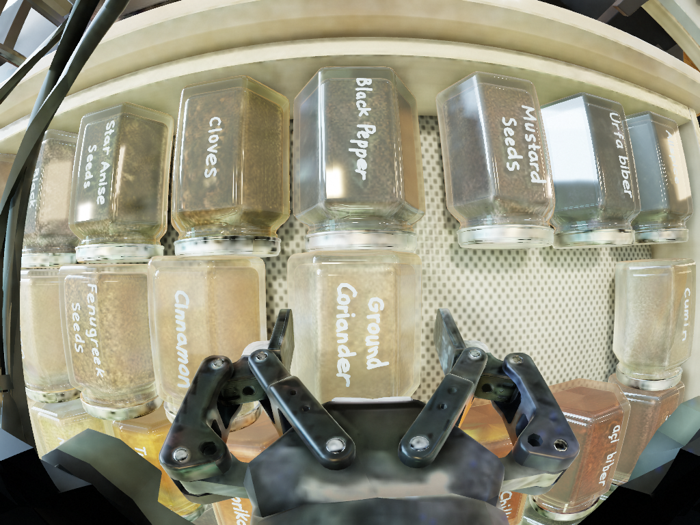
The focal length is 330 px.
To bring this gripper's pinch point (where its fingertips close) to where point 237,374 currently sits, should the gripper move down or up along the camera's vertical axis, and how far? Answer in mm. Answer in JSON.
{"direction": "down", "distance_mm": 18}

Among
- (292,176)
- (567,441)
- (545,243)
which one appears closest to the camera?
(567,441)

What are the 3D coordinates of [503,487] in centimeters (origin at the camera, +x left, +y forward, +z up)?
(-5.2, 8.6, -7.5)

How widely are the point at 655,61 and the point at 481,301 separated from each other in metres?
0.215

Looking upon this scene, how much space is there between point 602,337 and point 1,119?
0.530 meters

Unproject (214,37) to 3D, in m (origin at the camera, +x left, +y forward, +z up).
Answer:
(0.072, 0.139, 0.120)

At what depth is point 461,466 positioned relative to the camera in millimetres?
85

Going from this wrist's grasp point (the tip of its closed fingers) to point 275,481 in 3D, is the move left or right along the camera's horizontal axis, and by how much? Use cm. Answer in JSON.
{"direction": "left", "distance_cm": 3.1}

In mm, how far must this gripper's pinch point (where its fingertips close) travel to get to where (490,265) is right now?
102

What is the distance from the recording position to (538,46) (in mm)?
144

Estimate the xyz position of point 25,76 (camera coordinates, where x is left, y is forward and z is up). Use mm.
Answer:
(206, 114, 118)

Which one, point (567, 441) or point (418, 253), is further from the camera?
point (418, 253)

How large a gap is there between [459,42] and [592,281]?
209mm

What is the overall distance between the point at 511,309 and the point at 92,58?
322 mm

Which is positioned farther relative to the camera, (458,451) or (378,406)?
(378,406)

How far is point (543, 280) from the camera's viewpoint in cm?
22.3

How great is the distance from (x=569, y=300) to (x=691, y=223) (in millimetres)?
139

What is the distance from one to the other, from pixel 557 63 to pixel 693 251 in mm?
199

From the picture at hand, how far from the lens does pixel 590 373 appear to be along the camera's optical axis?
0.223 m

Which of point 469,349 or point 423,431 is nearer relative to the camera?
point 423,431

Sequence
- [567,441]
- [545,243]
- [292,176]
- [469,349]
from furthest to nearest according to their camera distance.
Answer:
[292,176]
[545,243]
[469,349]
[567,441]

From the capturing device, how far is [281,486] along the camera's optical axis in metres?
0.080

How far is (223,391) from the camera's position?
0.417 feet

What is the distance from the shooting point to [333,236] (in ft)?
0.522

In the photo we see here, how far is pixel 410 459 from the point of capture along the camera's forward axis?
0.084 meters

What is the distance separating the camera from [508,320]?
0.223 meters

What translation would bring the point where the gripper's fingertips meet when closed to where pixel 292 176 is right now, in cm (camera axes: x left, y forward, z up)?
(4.8, 3.5, 8.9)
